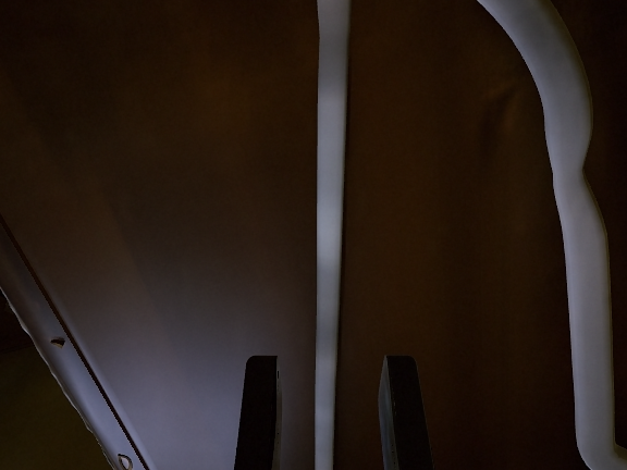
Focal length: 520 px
### nearer the camera? the spot at 322,404 or the clothes hanger at 586,305
Use a full sentence.
Measured from the camera, the closer of the spot at 322,404 and the clothes hanger at 586,305 is the clothes hanger at 586,305.

### Is the spot at 561,64 less than 0.2 meters out from the lens?
Yep

### Does the camera see the spot at 625,356 from a shorter distance than the spot at 344,215?
Nope

### Is the spot at 536,219 out past 0.08 meters from the camera?
Yep

### Estimate the camera's range to the spot at 308,281. Report lengths in metres. Use a full sentence.
As far as I can tell, the spot at 308,281 is 0.158 meters from the camera.

